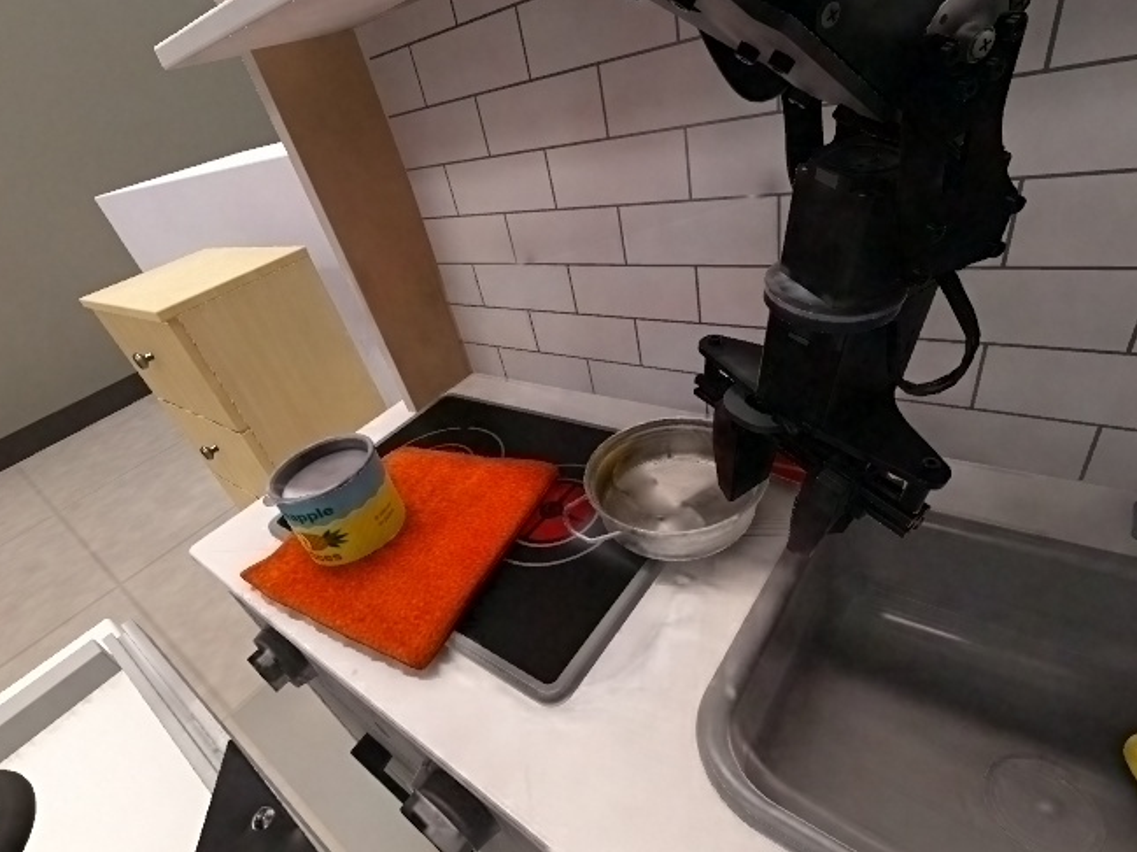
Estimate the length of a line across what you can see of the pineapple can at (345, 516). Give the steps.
Real span ≈ 6.1 cm
Edges: (300, 541), (395, 490)
Apparent span = sqrt((395 - 300)^2 + (541 - 490)^2) = 108 px
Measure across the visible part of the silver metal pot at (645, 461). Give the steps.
Real span ≈ 9.7 cm
Edges: (587, 465), (754, 506)
Apparent span = sqrt((754 - 587)^2 + (506 - 465)^2) = 172 px
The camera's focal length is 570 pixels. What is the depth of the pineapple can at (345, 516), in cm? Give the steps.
Depth = focal length * real span / apparent span = 570 * 6.1 / 108 = 32.2 cm
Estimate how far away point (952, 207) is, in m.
0.14
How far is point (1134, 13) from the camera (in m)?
0.20
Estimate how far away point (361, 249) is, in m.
0.44
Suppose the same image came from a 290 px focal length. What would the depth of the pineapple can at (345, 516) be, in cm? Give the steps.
Depth = focal length * real span / apparent span = 290 * 6.1 / 108 = 16.4 cm
